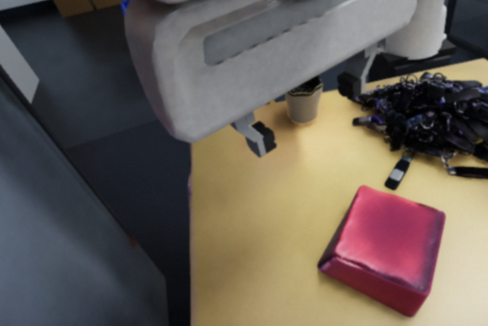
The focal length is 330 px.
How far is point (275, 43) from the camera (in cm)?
18.2
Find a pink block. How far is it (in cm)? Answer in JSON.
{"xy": [395, 233], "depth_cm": 39.6}
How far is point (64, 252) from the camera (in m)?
0.789
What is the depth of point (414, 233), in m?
0.392
